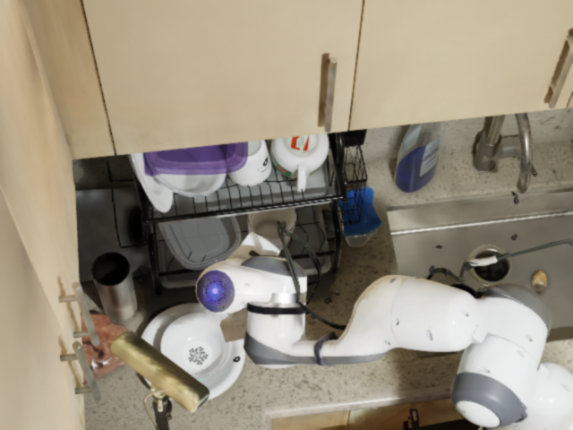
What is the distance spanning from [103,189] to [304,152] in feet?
1.956

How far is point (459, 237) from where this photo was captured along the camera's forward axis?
271.1cm

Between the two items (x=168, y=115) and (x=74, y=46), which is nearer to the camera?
(x=74, y=46)

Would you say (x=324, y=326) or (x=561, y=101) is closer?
(x=561, y=101)

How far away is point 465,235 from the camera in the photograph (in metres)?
2.714

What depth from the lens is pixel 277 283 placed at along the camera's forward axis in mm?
1777

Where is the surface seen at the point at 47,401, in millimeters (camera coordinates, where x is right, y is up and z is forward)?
(-298, -232, 1360)

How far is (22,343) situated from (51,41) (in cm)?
57.7

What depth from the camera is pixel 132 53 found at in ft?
5.561

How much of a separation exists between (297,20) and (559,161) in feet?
3.828

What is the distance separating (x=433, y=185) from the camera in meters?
2.599

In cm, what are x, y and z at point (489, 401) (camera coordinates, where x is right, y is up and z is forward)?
(28.9, -26.6, 156.1)

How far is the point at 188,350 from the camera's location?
7.753 ft

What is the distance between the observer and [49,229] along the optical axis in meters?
1.542

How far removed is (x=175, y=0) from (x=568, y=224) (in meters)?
1.463

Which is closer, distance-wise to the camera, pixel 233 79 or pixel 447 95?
pixel 233 79

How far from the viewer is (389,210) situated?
2586mm

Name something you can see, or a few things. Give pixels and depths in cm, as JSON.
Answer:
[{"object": "dish soap bottle", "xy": [424, 152], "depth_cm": 245.8}, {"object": "black dish rack", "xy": [340, 186], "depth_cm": 219.9}]
